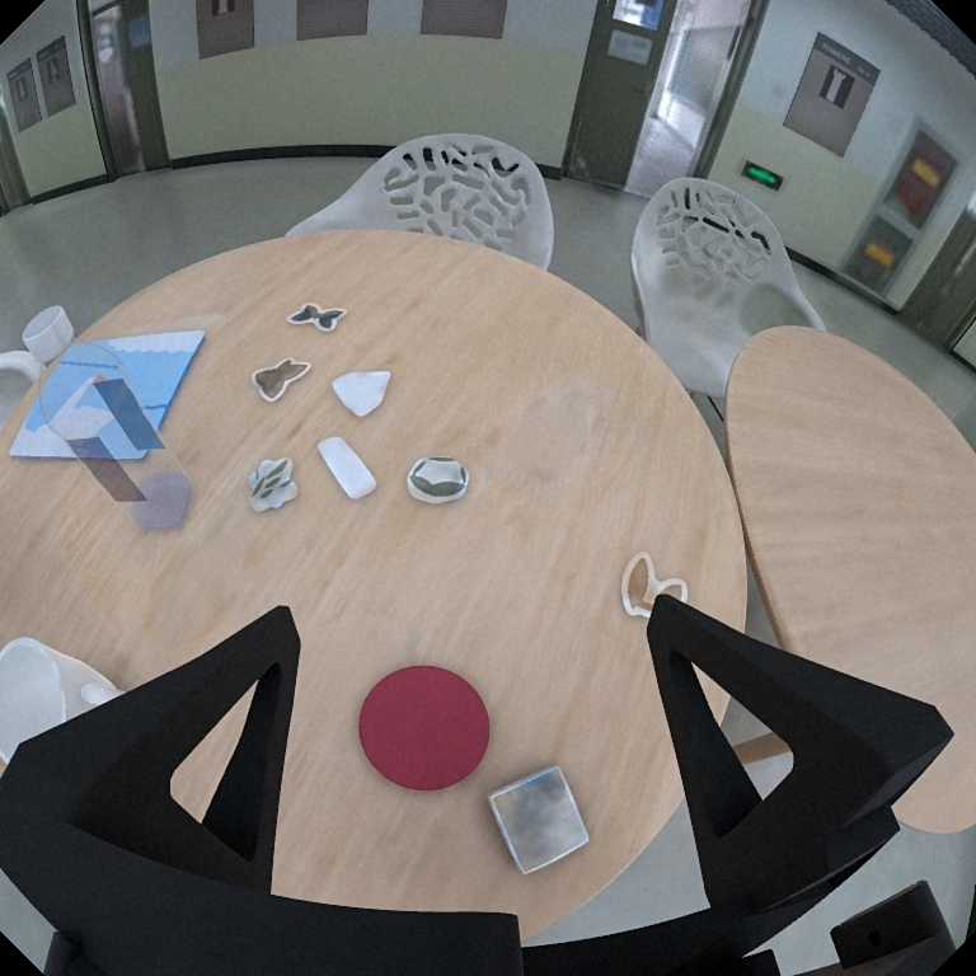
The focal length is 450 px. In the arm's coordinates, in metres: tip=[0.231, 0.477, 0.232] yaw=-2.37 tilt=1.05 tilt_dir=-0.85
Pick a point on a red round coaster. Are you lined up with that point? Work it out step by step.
Red round coaster: pixel (420, 717)
Where the gripper would land, going straight down: (446, 706)
Error right in the image ≈ -0.018 m
Error up in the image ≈ -0.008 m
Image right, in the arm's axes = (cos(yaw), sin(yaw)) = (cos(-2.37), sin(-2.37)) = (-0.717, -0.697)
Image up, in the arm's axes = (-sin(yaw), cos(yaw)) = (0.697, -0.717)
Move = error right × image right + error up × image up = -0.018 × (-0.717, -0.697) + (-0.008) × (0.697, -0.717) = (0.007, 0.018) m
Target = tip + move = (0.231, 0.477) + (0.007, 0.018) = (0.238, 0.495) m
Length of the move = √(0.007² + 0.018²) = 0.019 m
Lined up (within 0.02 m)? 0.019 < 0.02, so yes
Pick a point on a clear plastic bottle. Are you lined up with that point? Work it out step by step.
Clear plastic bottle: pixel (98, 427)
Where the gripper would land, going straight down: (446, 706)
Error right in the image ≈ -0.233 m
Error up in the image ≈ 0.132 m
Image right, in the arm's axes = (cos(yaw), sin(yaw)) = (cos(-2.37), sin(-2.37)) = (-0.717, -0.697)
Image up, in the arm's axes = (-sin(yaw), cos(yaw)) = (0.697, -0.717)
Move = error right × image right + error up × image up = -0.233 × (-0.717, -0.697) + 0.132 × (0.697, -0.717) = (0.259, 0.068) m
Target = tip + move = (0.231, 0.477) + (0.259, 0.068) = (0.490, 0.545) m
Length of the move = √(0.259² + 0.068²) = 0.268 m
Lined up (within 0.02 m)? 0.268 ≥ 0.02, so no
